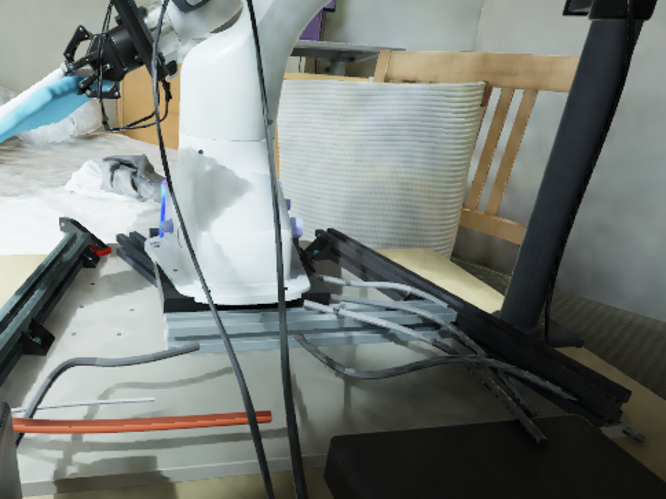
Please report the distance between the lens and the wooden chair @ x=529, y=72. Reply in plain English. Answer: About 117.4 centimetres.
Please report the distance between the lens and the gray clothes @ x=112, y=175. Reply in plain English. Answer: About 127.3 centimetres.
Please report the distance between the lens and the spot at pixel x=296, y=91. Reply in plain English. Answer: About 96.1 centimetres.
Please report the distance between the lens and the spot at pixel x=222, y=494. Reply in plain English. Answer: About 33.3 centimetres.
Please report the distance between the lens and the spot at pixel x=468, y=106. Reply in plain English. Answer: About 95.8 centimetres.
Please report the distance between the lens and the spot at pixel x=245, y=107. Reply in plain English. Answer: About 50.7 centimetres.
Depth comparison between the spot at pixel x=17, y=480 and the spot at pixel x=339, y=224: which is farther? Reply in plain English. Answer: That would be the spot at pixel x=339, y=224.
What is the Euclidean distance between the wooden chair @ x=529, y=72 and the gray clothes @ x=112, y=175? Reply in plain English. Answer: 100.1 centimetres
